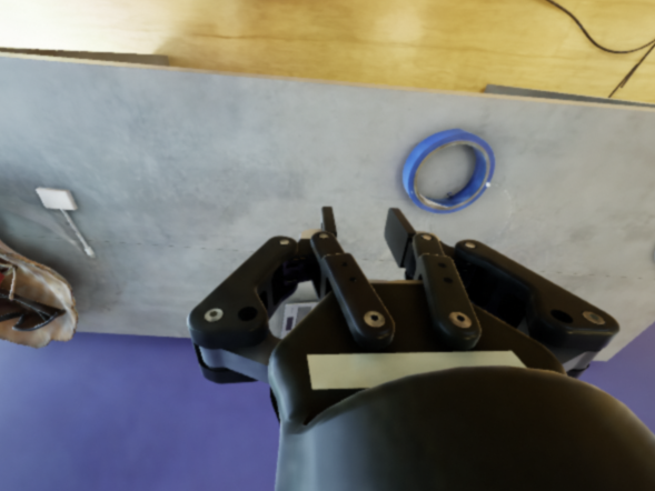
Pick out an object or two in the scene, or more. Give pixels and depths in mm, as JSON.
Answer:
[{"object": "white rectangular block", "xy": [62, 203], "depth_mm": 335}, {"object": "blue masking tape", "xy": [450, 139], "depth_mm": 275}]

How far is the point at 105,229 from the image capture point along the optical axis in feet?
1.199

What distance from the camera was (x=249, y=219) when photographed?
357mm

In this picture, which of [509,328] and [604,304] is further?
[604,304]

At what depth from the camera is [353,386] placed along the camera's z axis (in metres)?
0.064

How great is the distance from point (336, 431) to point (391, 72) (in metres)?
1.070

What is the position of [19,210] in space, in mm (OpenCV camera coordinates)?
(-419, -48, 348)

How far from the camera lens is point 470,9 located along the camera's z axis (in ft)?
2.608

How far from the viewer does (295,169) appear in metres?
0.317

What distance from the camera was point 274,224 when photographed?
362 mm

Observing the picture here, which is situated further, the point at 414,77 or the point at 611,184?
the point at 414,77

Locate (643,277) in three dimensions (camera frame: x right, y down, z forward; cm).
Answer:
(48.6, 4.8, 41.7)

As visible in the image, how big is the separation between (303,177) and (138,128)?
191 mm

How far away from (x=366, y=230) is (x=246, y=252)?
0.179m

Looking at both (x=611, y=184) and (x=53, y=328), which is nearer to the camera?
(x=611, y=184)

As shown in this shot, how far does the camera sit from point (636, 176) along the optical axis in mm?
324

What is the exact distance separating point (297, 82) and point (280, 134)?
0.181 feet

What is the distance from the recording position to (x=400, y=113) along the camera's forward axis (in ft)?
0.927
